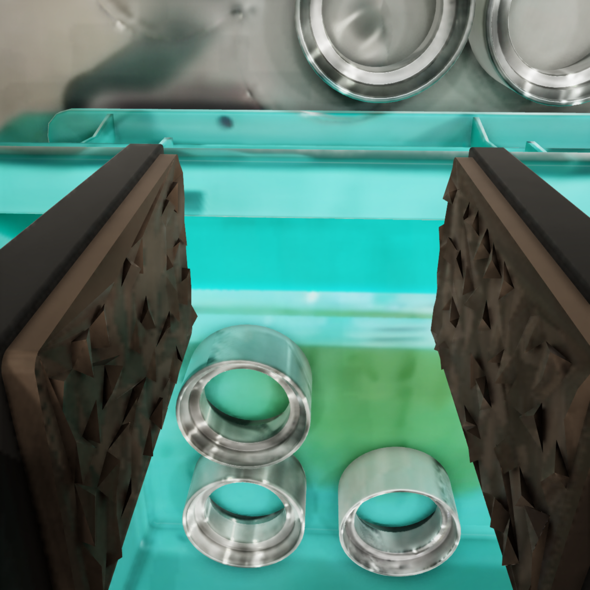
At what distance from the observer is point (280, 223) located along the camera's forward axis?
34.0cm

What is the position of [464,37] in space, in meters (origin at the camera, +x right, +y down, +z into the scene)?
(0.070, -0.107, 0.268)

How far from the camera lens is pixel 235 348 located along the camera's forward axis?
1.132 ft

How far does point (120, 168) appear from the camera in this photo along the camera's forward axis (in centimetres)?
6.8

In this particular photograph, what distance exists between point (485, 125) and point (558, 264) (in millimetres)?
272

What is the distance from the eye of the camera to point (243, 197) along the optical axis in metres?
0.201

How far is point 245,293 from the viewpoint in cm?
36.0

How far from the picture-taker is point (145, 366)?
6.2cm

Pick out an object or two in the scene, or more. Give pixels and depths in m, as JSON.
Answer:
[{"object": "silver metal ring", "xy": [366, 548], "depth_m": 0.406}]

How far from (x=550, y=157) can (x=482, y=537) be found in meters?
0.316

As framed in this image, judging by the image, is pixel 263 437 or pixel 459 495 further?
pixel 459 495

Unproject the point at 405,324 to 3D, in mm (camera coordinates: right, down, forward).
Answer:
(62, 16, 364)

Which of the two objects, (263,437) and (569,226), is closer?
(569,226)

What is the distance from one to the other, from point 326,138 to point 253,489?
9.41 inches

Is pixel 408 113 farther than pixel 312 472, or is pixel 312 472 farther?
pixel 312 472

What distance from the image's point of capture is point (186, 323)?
80 mm

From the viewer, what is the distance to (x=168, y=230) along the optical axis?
0.071 meters

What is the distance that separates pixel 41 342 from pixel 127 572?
0.414 metres
